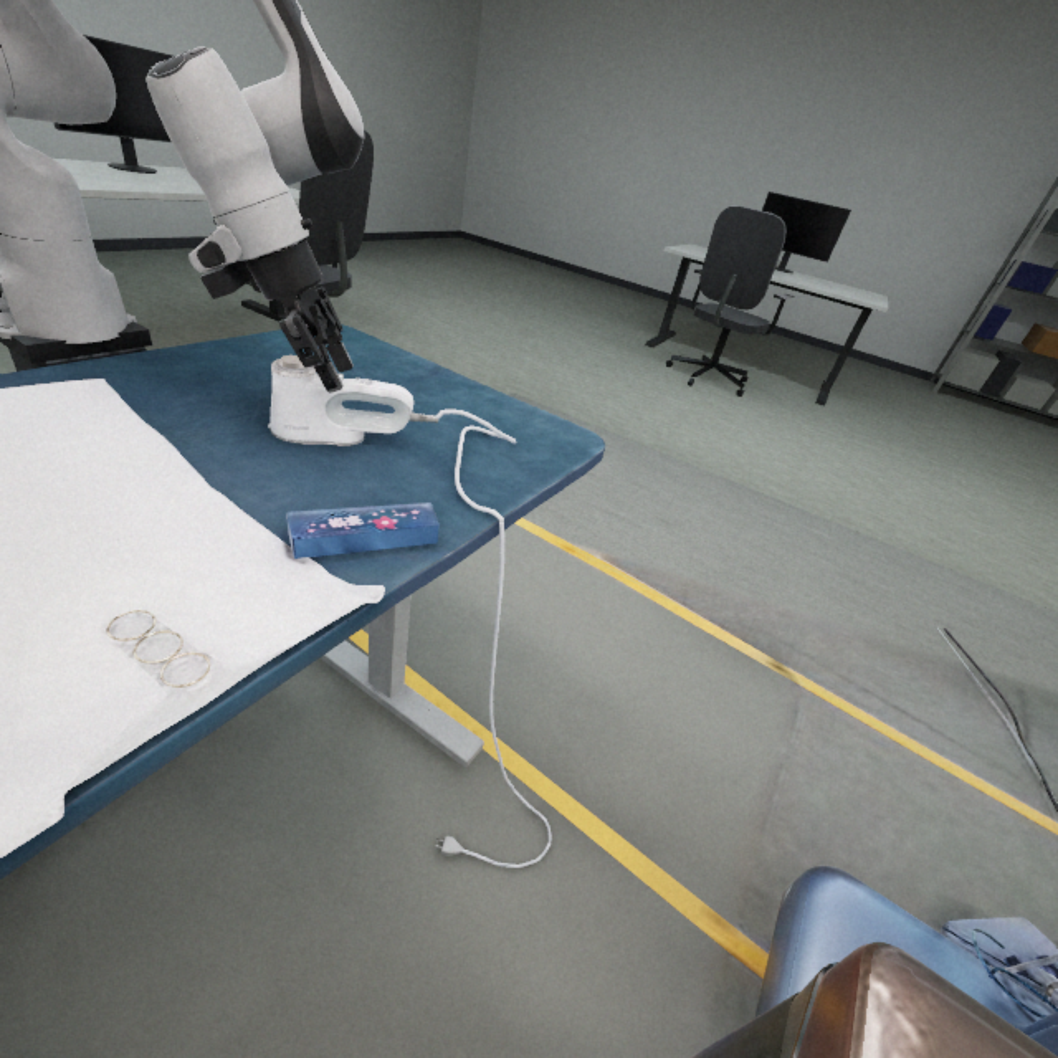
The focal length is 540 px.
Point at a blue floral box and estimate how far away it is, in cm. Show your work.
Pixel: (354, 536)
Endpoints: (289, 535), (439, 525)
Apparent span = sqrt((439 - 289)^2 + (535 - 525)^2) = 150 px
True span: about 15.6 cm
Depth = focal length * true span / apparent span = 540 * 15.6 / 150 = 56.2 cm
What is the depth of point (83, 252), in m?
0.806
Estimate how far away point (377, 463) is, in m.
0.751
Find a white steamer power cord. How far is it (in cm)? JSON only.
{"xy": [447, 850], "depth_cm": 109.9}
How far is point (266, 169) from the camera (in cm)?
58.0
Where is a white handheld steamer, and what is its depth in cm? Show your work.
Pixel: (318, 410)
Endpoints: (271, 398), (412, 406)
Apparent span = sqrt((412 - 271)^2 + (406 - 398)^2) = 141 px
True span: about 18.6 cm
Depth = focal length * true span / apparent span = 540 * 18.6 / 141 = 71.2 cm
